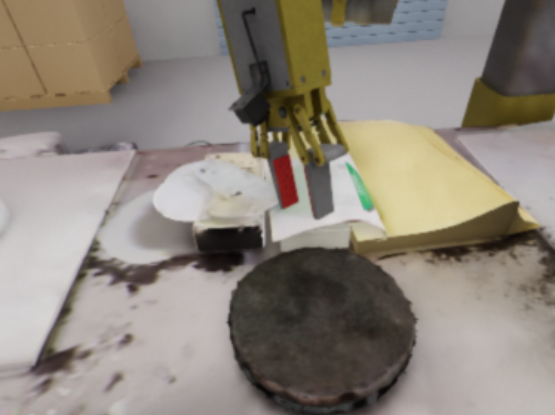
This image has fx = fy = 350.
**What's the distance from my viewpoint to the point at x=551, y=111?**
32.9 inches

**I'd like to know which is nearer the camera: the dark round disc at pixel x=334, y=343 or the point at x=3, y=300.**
the dark round disc at pixel x=334, y=343

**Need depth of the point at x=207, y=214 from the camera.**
20.0 inches

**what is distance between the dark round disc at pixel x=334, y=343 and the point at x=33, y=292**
15.9 inches

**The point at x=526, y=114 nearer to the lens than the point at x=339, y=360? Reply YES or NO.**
NO

